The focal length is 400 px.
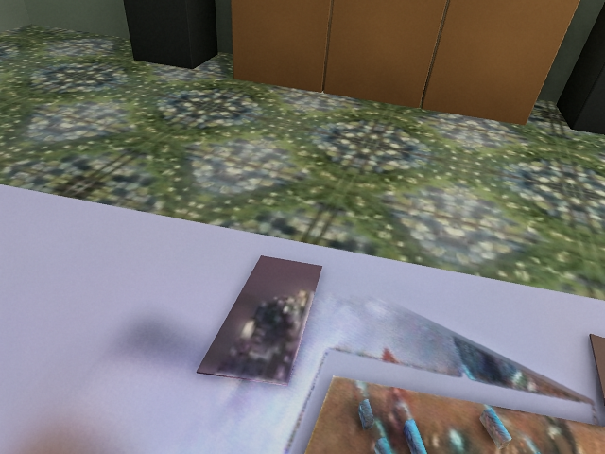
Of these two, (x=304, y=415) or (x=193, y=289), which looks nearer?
(x=304, y=415)

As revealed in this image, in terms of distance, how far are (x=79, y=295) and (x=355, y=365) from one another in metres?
0.202

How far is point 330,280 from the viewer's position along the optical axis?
1.054 ft

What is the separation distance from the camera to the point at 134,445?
214mm

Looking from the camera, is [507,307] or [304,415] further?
[507,307]

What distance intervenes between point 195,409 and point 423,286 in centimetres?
19.3

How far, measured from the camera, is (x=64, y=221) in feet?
1.164

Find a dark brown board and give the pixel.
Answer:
(242, 349)

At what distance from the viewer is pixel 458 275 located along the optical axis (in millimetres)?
336

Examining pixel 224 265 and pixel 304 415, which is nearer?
pixel 304 415

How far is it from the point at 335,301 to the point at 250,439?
0.380 feet

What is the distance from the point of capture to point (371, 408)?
0.235 m

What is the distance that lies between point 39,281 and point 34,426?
0.382ft

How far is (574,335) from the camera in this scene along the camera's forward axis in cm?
29.5

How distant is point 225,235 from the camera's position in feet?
1.165

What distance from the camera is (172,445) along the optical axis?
216 millimetres

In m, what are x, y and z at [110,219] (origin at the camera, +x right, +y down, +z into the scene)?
(-0.173, -0.006, 0.361)

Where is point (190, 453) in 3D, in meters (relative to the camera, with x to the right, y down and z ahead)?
(-0.059, 0.120, 0.213)
